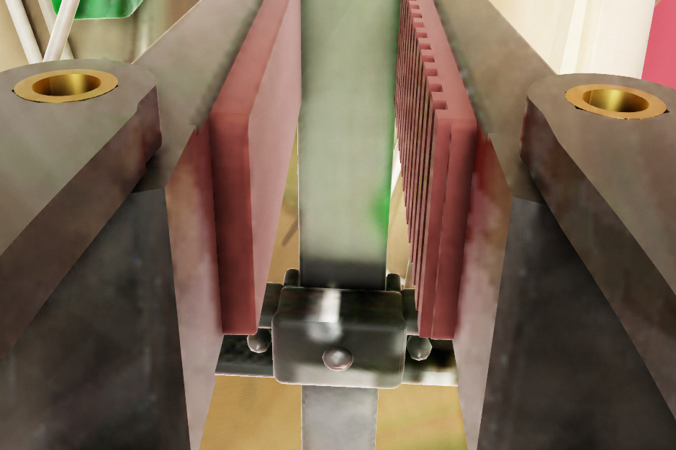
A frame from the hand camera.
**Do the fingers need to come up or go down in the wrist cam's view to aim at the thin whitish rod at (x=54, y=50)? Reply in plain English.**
That's a move down.

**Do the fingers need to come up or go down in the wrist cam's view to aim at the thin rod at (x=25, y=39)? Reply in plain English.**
That's a move down.

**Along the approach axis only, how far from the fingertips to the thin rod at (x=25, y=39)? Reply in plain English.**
Still 8.4 inches.

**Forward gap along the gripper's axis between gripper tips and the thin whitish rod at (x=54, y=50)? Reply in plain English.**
Around 6.7 inches forward.

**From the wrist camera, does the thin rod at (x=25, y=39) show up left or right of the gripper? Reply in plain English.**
Should be left.

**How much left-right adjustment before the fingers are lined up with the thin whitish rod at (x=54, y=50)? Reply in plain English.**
Should be 4.7 inches left.

